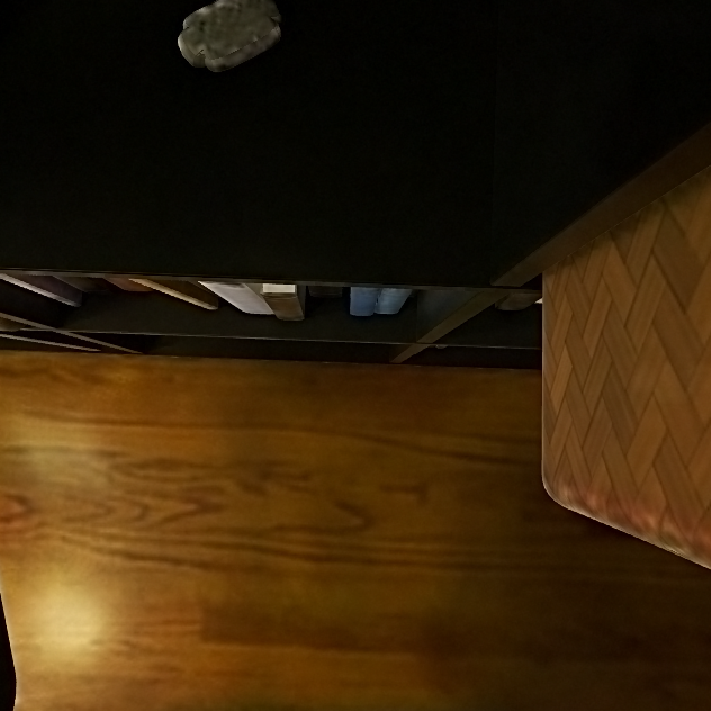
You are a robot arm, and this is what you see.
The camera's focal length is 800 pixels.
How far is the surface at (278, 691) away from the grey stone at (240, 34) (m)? 0.954 m
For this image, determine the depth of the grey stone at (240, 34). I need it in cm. 39.7 cm
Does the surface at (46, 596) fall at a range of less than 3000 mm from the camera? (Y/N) Y
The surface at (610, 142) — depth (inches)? 9.2 in
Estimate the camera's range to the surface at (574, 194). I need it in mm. 267 mm
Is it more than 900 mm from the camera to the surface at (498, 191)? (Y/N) N
